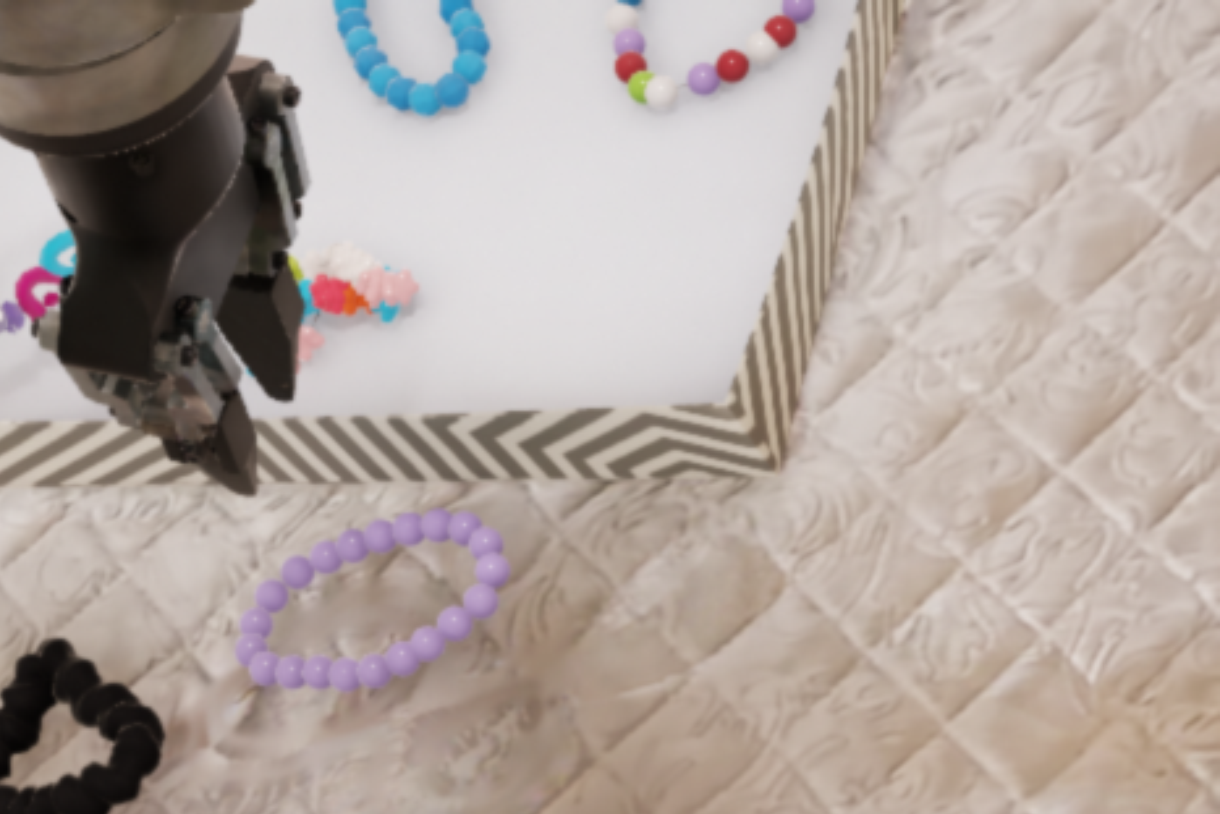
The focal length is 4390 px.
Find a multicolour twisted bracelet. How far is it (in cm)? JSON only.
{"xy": [373, 286], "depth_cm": 126.3}
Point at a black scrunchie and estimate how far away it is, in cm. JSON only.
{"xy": [92, 700], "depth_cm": 123.7}
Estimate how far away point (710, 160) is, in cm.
124.4
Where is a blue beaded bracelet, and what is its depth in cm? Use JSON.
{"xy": [357, 24], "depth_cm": 133.6}
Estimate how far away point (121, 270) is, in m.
1.05
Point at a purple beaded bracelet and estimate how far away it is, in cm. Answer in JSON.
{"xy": [252, 632], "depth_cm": 122.9}
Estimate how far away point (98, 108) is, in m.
0.97
